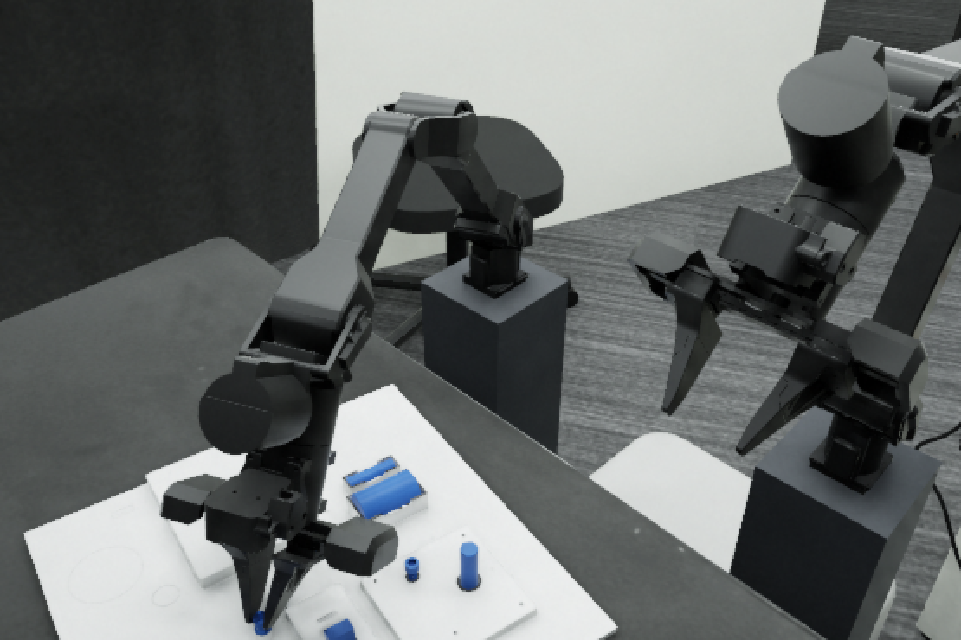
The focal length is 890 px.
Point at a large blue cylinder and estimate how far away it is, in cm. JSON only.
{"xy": [373, 505], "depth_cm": 81.7}
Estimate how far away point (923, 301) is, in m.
0.80
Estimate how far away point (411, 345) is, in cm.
230.0
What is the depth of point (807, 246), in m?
0.48
